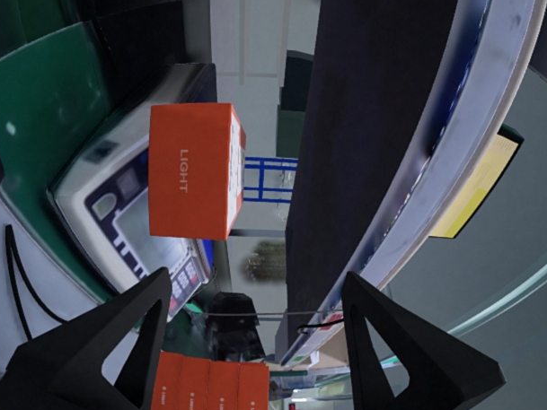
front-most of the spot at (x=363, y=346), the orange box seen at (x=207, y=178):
The spot at (x=363, y=346).
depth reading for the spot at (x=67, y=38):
14.8 cm.
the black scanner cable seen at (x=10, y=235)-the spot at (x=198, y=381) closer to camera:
The black scanner cable seen at (x=10, y=235).
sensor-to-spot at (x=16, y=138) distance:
11.8 cm.
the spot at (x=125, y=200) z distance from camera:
19.8 cm.
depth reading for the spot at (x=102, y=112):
23.7 cm.
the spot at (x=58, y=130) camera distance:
16.8 cm.
